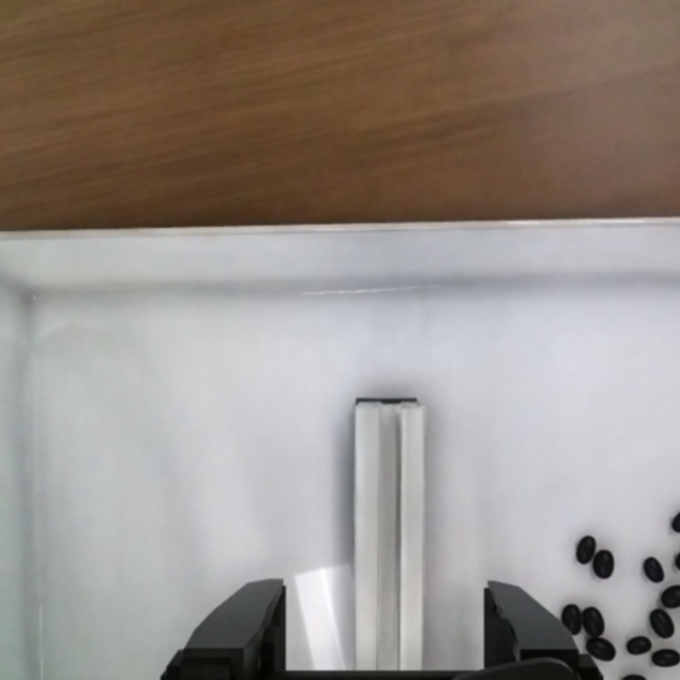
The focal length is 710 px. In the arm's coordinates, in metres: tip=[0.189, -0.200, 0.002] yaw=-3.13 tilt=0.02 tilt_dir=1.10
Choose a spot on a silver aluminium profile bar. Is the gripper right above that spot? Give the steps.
Silver aluminium profile bar: at (379, 621)
Where the gripper would land: (385, 614)
Offset right in the picture ≈ -0.001 m
Offset up in the picture ≈ -0.002 m
Picture right, in the arm's axes = (cos(yaw), sin(yaw)) = (cos(-3.13), sin(-3.13)) = (-1.000, -0.012)
Picture up, in the arm's axes = (-sin(yaw), cos(yaw)) = (0.012, -1.000)
Move = offset right × picture right + offset up × picture up = -0.001 × (-1.000, -0.012) + (-0.002) × (0.012, -1.000) = (0.001, 0.002) m
Goal = tip + move = (0.189, -0.200) + (0.001, 0.002) = (0.190, -0.198) m
Length of the move = √(0.001² + 0.002²) = 0.002 m
Lined up (within 0.02 m)? 0.002 < 0.02, so yes
